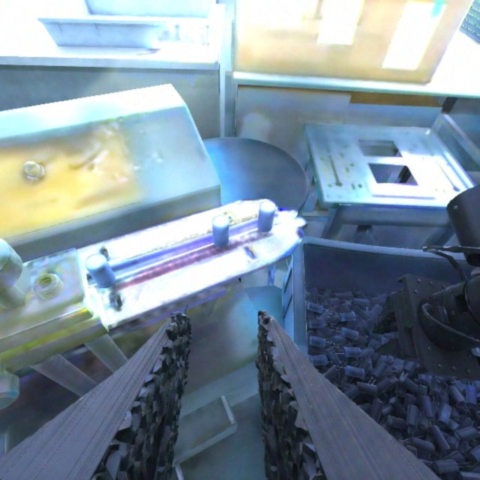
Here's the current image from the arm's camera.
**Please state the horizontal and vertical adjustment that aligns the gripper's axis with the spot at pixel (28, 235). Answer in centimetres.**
The in-plane displacement from the gripper axis to the spot at pixel (28, 235) amounts to 15.0 centimetres to the left and 2.6 centimetres down.

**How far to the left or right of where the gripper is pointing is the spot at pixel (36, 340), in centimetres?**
The lateral shift required before the jaws line up with the spot at pixel (36, 340) is 8.3 centimetres to the left.

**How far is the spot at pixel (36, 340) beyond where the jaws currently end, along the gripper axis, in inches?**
Looking down the gripper's axis, the fingertips are behind the spot at pixel (36, 340) by 0.8 inches.

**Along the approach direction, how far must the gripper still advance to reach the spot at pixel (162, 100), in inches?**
The approach depth from the fingertips to the spot at pixel (162, 100) is about 9.4 inches.

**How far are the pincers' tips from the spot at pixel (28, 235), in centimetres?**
The separation between the fingertips and the spot at pixel (28, 235) measures 19.4 centimetres.

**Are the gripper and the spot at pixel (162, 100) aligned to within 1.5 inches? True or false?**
False

